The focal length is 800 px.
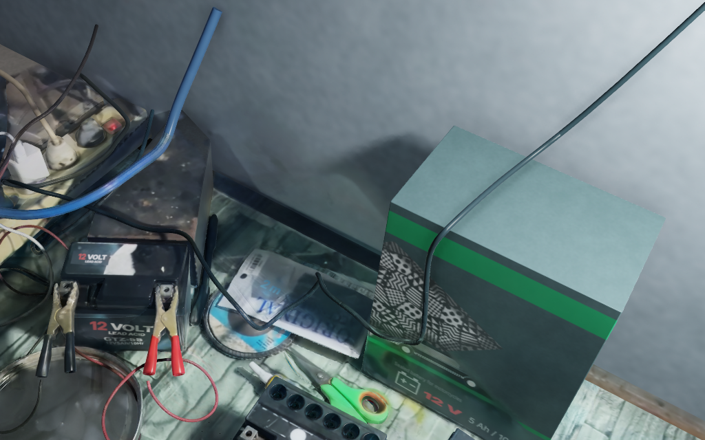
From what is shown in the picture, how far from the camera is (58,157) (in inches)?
35.18

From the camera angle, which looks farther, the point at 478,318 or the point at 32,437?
the point at 32,437

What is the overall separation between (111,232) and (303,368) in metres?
0.24

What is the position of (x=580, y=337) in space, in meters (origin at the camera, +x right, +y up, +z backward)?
(0.174, -0.090, -0.611)

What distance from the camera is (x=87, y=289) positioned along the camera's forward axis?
761mm

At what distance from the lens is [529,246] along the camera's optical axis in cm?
60.7

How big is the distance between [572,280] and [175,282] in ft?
1.23

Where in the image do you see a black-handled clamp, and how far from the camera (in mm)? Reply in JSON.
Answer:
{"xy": [62, 322], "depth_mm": 725}

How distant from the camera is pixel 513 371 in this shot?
680mm

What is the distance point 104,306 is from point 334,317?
226 mm

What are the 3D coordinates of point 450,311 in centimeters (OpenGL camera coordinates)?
(8.2, -7.7, -67.3)

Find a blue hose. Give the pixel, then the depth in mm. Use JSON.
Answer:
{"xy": [116, 180], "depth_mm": 813}

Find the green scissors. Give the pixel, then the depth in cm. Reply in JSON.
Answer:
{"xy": [343, 401], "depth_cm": 77.7}

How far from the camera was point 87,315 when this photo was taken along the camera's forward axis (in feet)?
2.48

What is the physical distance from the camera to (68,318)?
0.73 meters

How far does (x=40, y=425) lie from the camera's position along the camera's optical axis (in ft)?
2.44

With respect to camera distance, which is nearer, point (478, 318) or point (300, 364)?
point (478, 318)

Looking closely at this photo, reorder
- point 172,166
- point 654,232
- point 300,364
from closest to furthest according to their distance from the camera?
point 654,232 → point 300,364 → point 172,166

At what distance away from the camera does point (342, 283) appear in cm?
85.1

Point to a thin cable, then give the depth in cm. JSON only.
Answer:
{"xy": [62, 98], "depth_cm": 83.3}

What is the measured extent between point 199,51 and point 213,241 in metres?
0.21

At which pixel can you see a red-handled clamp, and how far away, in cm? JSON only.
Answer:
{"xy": [160, 328], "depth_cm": 72.9}
